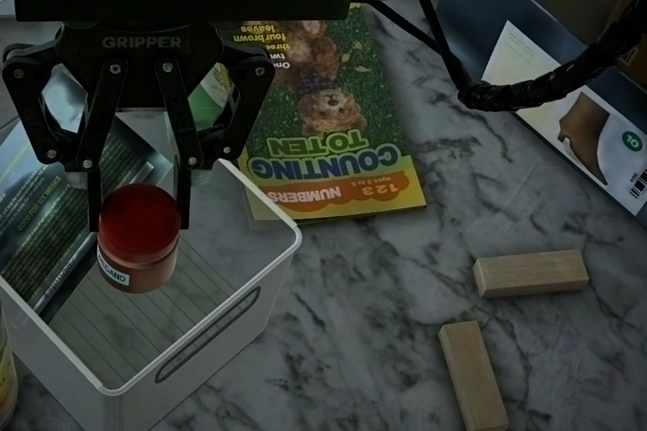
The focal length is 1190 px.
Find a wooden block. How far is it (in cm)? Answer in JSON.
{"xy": [468, 352], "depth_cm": 79.4}
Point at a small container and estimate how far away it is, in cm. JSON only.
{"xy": [158, 272], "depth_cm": 65.3}
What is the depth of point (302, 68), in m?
0.92
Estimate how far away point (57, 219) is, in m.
0.77
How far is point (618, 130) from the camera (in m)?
0.83
